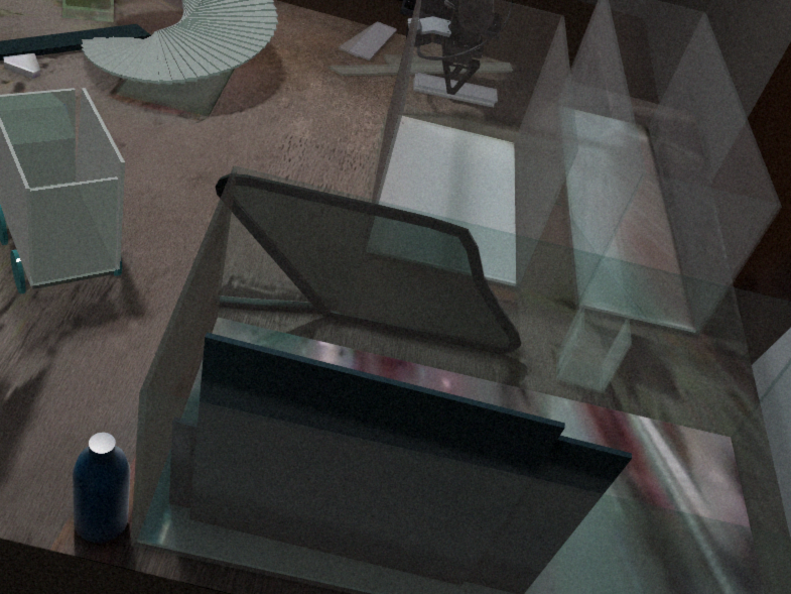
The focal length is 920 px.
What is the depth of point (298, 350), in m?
1.13
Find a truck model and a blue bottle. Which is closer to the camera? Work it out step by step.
Truck model: pixel (22, 127), depth ≈ 112.4 cm
Blue bottle: pixel (107, 517), depth ≈ 86.6 cm
Compare the depths: 86.6 < 112.4
Answer: blue bottle
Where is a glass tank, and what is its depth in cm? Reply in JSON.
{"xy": [641, 356], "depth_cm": 110.3}
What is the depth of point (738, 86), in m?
2.73
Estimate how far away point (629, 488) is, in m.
1.08
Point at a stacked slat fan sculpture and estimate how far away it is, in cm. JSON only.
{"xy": [214, 50], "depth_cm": 144.7}
